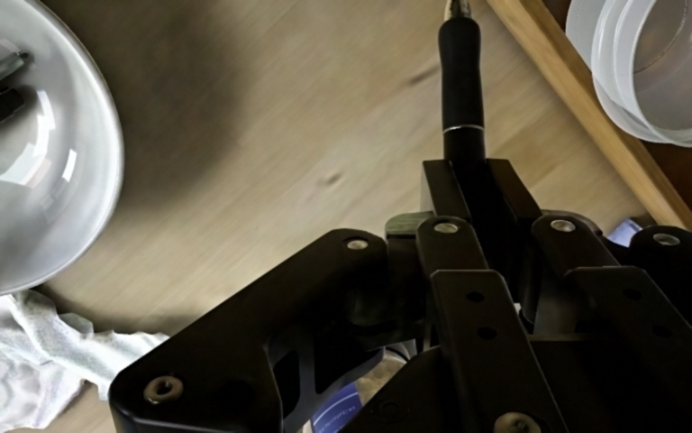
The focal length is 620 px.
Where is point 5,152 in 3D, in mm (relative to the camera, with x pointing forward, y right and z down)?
(288, -158, -29)

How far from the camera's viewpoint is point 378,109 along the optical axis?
318 mm

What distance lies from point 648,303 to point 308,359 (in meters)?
0.055

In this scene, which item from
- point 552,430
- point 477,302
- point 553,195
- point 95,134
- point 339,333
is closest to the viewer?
point 552,430

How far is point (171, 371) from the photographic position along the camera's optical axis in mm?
86

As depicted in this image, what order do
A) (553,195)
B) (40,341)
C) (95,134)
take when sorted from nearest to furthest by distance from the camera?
(95,134)
(40,341)
(553,195)

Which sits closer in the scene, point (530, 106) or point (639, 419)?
point (639, 419)

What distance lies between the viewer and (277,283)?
4.15 inches

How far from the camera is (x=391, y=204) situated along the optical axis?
1.131 feet

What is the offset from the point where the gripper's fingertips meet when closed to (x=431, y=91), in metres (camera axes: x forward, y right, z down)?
(0.149, 0.012, -0.058)

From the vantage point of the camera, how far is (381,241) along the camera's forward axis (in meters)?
0.118

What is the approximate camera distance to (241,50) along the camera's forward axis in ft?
0.962

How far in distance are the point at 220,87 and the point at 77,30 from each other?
0.066 m

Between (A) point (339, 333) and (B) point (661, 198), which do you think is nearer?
(A) point (339, 333)

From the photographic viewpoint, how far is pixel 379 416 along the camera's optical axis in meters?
0.083

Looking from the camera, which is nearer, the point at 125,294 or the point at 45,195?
the point at 45,195

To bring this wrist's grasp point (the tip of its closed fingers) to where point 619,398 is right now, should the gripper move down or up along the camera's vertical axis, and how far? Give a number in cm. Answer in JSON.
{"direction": "down", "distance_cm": 3.1}

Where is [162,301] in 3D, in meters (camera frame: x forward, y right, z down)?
(0.348, -0.103, 0.048)

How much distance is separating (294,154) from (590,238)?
218mm

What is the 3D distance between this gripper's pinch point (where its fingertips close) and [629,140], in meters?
0.160

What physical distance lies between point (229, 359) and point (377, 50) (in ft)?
0.790

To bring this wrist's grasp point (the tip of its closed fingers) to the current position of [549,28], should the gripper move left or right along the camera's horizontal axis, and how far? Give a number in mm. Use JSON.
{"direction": "right", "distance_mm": 52}

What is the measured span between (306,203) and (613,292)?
0.248 meters

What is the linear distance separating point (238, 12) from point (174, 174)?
8.7 centimetres

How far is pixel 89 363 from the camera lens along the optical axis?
0.333 metres

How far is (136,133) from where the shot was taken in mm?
303

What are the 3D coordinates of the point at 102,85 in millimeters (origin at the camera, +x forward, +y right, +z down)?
(238, -93, -50)
